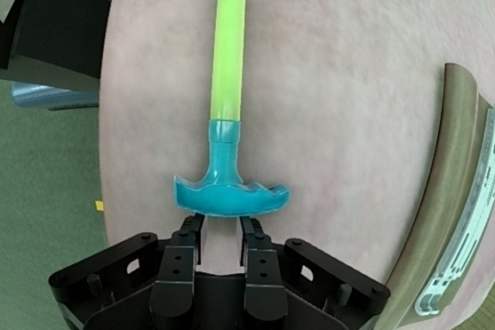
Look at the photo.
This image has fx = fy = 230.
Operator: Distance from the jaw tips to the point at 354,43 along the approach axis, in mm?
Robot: 14 mm
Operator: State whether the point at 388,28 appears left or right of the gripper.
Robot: right
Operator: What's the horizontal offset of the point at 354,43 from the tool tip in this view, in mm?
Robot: right: 101 mm
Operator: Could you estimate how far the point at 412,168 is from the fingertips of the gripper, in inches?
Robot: 6.8 in
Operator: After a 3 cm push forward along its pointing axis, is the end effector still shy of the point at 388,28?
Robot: no
